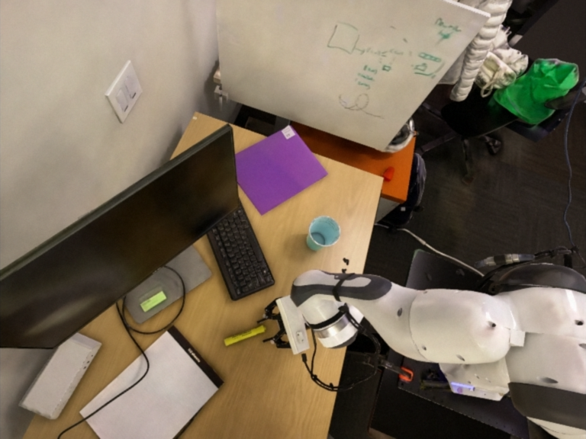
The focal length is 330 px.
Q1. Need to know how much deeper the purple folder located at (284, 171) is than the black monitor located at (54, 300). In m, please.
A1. 0.562

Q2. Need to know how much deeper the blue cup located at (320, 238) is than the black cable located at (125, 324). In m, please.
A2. 0.178

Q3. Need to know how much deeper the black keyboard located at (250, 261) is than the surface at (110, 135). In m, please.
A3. 0.172

